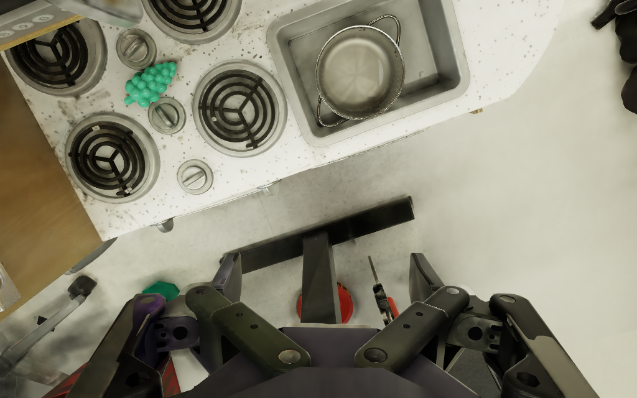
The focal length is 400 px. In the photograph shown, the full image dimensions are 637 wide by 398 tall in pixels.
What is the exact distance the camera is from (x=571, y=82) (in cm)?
112.3

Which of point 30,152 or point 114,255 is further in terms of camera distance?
point 114,255

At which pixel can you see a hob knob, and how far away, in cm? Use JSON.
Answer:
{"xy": [135, 46], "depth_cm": 53.1}

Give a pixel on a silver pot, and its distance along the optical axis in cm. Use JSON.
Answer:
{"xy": [335, 65], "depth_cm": 62.4}

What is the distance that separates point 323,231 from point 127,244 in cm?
60.7

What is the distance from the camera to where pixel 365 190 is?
1.202 metres

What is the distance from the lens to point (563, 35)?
1088 millimetres

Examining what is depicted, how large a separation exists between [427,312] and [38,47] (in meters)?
0.633

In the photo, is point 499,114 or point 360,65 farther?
point 499,114

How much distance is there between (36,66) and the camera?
0.540m

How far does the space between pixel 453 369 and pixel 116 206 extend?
0.545 m

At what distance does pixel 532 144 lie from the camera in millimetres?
1171

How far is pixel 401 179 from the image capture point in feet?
3.917

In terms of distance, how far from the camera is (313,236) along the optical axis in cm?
117.0

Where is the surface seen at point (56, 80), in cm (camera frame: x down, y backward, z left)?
(-16.5, -55.6, 36.3)

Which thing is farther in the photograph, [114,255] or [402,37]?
[114,255]

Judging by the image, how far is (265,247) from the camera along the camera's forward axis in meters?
1.208

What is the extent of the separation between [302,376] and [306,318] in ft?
2.390

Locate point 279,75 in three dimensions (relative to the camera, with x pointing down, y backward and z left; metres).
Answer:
(-0.173, -0.561, 0.054)
